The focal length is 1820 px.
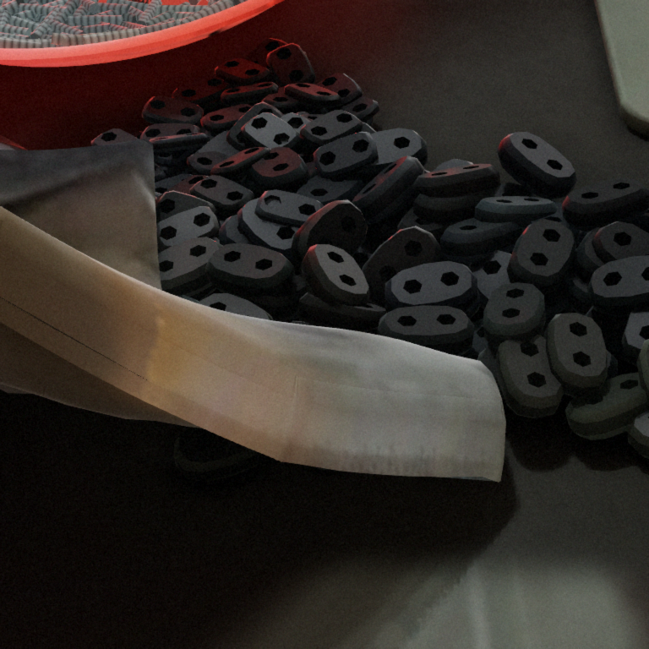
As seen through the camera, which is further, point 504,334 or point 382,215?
point 382,215

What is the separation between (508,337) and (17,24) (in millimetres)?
214

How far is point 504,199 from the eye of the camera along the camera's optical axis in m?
0.449

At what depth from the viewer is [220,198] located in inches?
18.18

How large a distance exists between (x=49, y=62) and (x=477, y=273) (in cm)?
14.5

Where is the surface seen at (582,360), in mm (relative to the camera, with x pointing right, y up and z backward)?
(58, -8, -407)

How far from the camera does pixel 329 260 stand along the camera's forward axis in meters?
0.429

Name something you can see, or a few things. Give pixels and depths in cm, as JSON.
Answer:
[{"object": "orange dish", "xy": [215, 26], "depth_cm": 50.7}]

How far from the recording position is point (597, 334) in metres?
0.411

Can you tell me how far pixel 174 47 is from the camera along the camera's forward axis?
529 mm

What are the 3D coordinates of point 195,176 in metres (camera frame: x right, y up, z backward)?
(-0.034, 0.039, -0.476)

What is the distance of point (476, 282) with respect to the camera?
427 mm

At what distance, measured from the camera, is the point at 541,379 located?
405mm

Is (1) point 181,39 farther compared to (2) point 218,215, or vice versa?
(1) point 181,39

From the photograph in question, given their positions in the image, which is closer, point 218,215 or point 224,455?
point 224,455

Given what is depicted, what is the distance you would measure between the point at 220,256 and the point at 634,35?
0.156 metres

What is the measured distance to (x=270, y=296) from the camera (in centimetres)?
43.0

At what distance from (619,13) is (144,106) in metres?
0.141
